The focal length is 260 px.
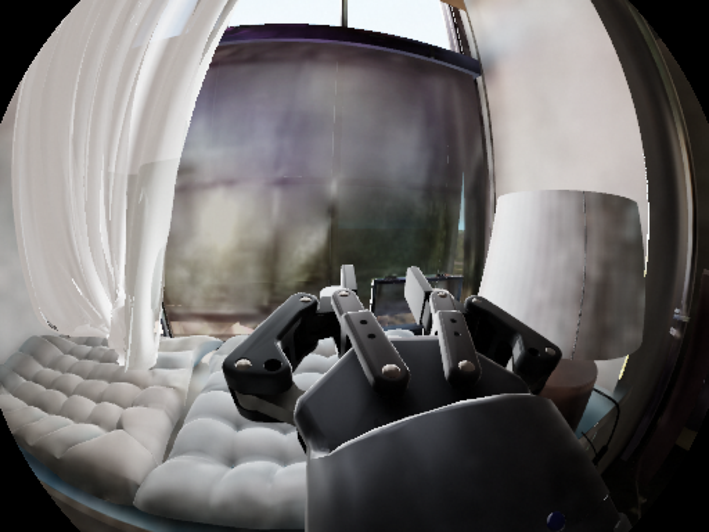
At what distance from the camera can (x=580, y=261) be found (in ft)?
0.611

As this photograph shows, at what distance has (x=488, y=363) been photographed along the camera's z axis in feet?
0.284

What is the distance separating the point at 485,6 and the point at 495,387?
3.525ft

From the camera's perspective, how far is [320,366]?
0.431 metres

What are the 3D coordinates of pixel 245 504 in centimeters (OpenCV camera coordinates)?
(-10.1, 22.2, 15.8)

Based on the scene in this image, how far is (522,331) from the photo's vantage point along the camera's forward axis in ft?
0.330

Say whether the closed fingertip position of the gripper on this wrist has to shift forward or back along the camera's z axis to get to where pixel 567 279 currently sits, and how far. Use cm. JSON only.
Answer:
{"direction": "forward", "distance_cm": 1.9}

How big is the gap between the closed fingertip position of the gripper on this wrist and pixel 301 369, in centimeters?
31.4

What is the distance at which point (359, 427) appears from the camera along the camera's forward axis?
63 millimetres

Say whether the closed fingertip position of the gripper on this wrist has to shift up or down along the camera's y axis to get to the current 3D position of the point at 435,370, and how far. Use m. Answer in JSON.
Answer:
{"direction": "down", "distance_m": 0.028}

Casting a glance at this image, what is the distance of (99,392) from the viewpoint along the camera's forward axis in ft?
0.804

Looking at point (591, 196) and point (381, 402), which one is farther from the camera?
point (591, 196)

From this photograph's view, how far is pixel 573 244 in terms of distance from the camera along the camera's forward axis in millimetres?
192

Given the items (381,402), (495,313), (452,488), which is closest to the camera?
(452,488)

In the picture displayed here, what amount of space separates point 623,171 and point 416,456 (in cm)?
58.4

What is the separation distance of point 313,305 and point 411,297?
0.231ft

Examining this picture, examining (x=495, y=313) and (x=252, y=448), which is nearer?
(x=495, y=313)

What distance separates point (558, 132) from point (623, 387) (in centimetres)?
57.0

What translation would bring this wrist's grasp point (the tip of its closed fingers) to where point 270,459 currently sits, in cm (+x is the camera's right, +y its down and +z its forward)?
(-10.9, 20.5, 5.0)

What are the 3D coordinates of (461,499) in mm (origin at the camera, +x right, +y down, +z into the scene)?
(16, 34, 25)

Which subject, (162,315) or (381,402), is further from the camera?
(162,315)

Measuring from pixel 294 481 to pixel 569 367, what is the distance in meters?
0.366

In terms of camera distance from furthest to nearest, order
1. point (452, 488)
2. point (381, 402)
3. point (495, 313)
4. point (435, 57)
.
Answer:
point (435, 57)
point (495, 313)
point (381, 402)
point (452, 488)

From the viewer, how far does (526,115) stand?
50.5 cm

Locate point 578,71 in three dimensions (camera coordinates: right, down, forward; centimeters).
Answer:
(49.2, -42.8, 31.0)

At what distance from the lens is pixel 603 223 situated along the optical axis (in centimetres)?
17.4

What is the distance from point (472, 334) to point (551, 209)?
0.187 metres
